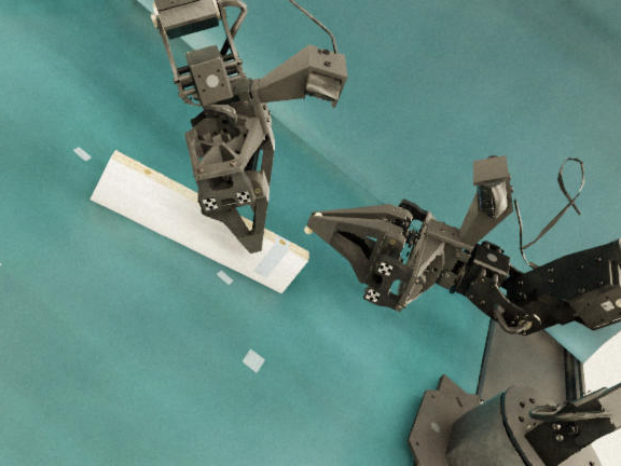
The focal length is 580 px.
Less than 40 inches between the lens and the wooden board located at x=201, y=234? Write 1 for yes and 0 for no.
=> 1
8.5 inches: is the point at x=154, y=289 farther than that from the camera? Write 1 for yes and 0 for no.
=> 1
Where along the depth axis is the point at x=30, y=286, counting from the camera in inches? Roughly is fine.
=> approx. 18 inches
